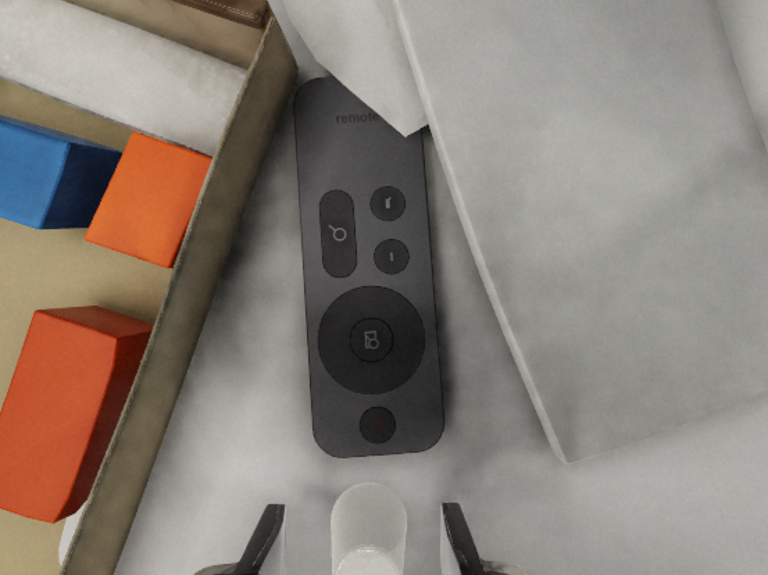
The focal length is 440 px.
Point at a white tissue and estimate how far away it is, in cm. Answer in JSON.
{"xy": [354, 34], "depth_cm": 16.5}
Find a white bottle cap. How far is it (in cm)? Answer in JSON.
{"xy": [364, 534], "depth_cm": 13.7}
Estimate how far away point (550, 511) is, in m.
0.165
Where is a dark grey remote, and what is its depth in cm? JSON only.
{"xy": [377, 270], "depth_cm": 16.3}
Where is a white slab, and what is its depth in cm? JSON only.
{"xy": [575, 29], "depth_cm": 16.1}
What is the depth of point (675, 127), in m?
0.165
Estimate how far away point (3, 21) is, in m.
0.160
